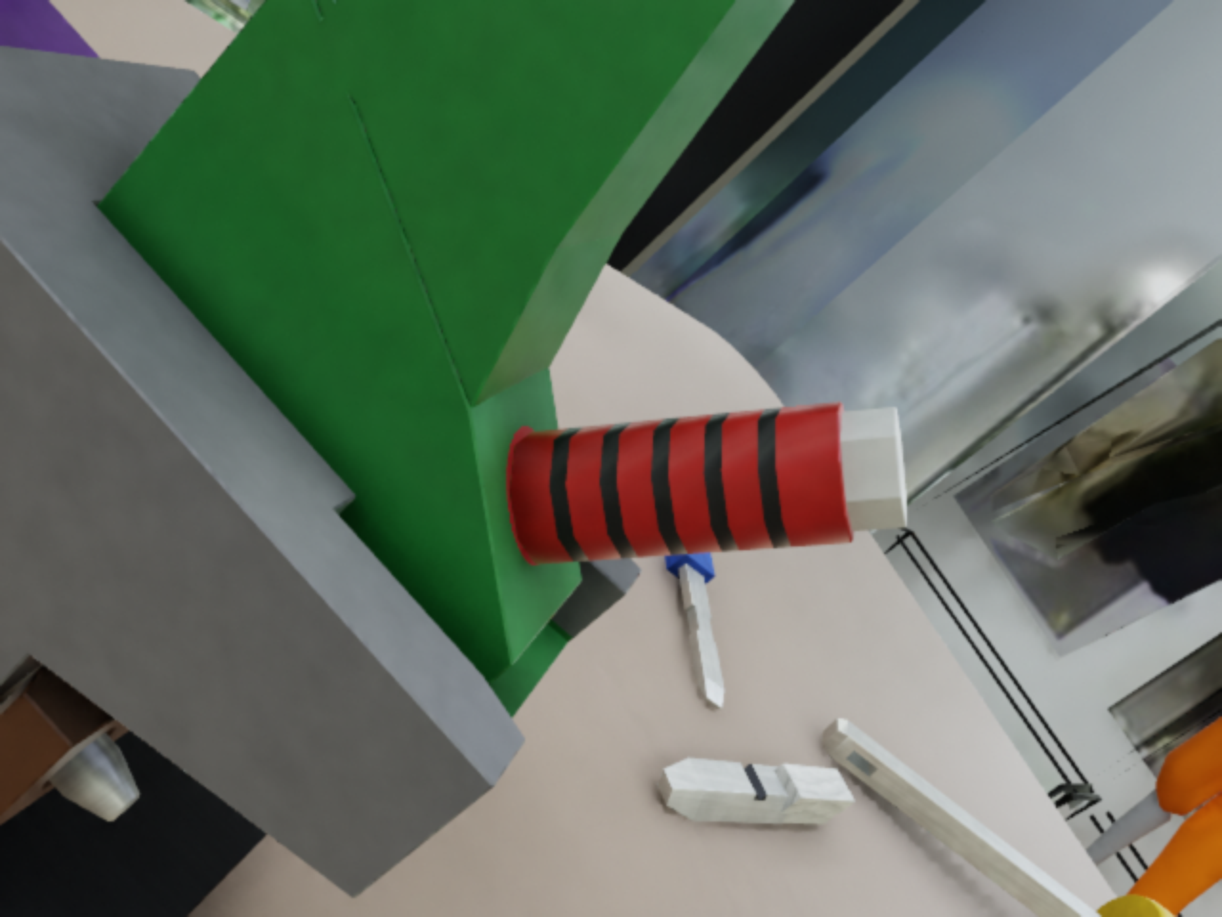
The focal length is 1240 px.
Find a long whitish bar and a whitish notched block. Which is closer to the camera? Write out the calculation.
Long whitish bar: at (1014, 864), depth ~ 45.0 cm
Whitish notched block: at (787, 795), depth ~ 37.1 cm
Compare the depths: 37.1 < 45.0
Closer to the camera: whitish notched block
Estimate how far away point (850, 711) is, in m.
0.50
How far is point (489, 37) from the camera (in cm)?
12.4
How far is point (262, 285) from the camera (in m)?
0.14
